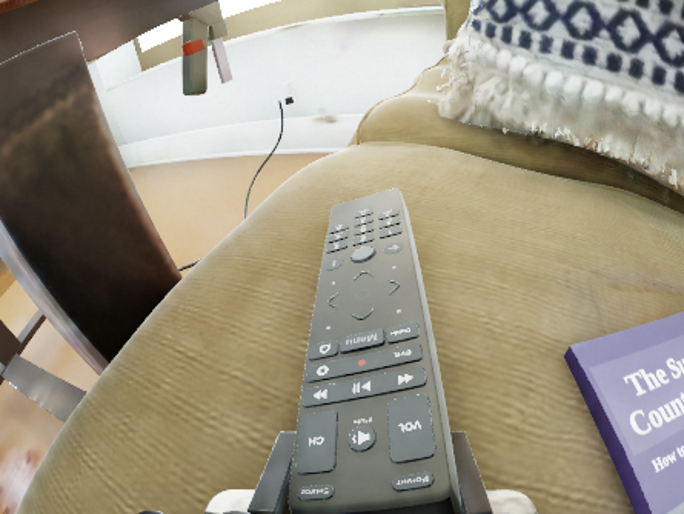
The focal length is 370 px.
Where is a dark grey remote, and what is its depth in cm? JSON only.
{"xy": [363, 305], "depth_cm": 13.5}
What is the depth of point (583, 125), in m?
0.276
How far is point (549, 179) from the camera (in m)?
0.300
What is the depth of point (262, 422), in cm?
13.5
